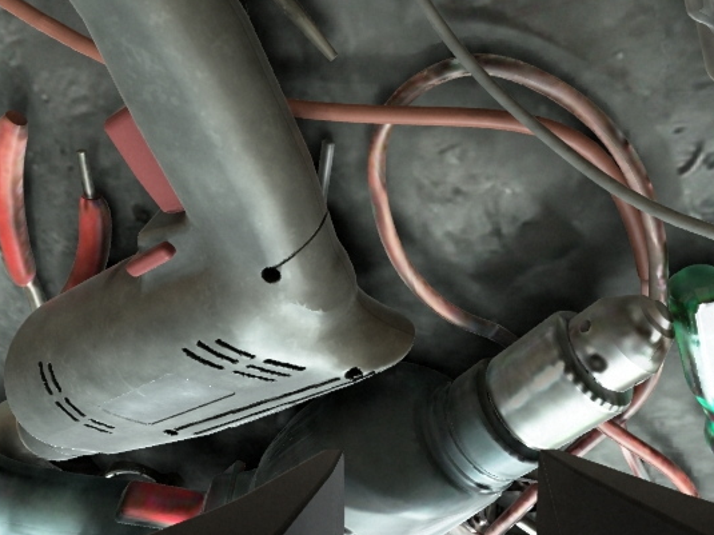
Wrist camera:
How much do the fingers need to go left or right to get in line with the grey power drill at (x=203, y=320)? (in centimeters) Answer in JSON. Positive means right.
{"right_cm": -6.9}
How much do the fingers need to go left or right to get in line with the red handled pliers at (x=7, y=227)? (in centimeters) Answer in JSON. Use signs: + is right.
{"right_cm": -17.8}
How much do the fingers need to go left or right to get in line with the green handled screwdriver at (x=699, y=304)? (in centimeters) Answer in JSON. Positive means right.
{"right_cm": 9.1}
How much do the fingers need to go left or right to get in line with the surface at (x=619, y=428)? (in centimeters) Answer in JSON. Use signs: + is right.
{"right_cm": 8.3}
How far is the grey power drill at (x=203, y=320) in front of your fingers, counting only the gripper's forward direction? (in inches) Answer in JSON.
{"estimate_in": 4.1}
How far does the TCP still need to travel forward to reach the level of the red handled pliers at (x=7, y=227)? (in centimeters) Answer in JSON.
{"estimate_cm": 17.8}
